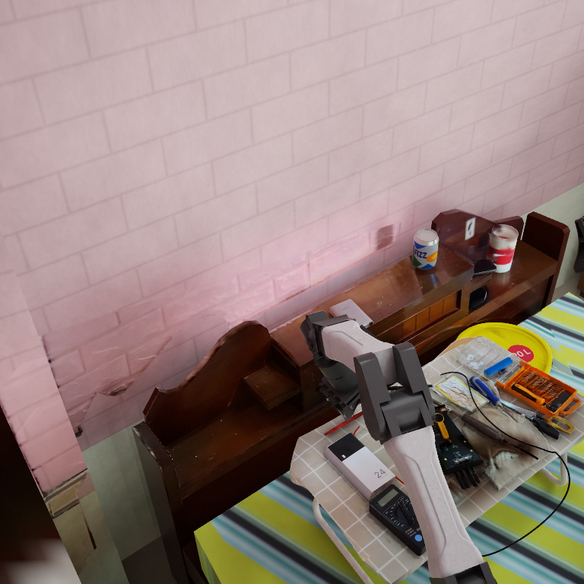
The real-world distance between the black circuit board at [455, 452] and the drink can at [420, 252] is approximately 0.6 m.
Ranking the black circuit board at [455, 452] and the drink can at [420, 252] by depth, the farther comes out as the drink can.
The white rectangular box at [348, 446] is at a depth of 1.4 m.
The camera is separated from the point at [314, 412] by 1.7 m.
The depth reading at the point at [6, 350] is 1.3 m.
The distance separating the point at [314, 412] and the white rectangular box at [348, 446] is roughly 0.3 m.
